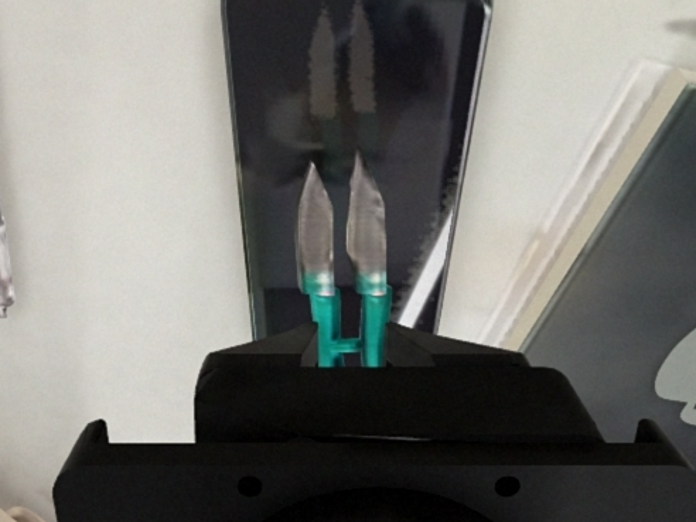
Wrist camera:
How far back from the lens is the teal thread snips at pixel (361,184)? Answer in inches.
6.9 inches

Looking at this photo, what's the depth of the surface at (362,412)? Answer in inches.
5.0 inches

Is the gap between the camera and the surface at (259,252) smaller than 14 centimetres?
No

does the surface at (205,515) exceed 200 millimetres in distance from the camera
No

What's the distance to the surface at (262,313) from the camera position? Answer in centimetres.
27.6 centimetres

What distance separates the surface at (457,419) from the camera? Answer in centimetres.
12.2 centimetres

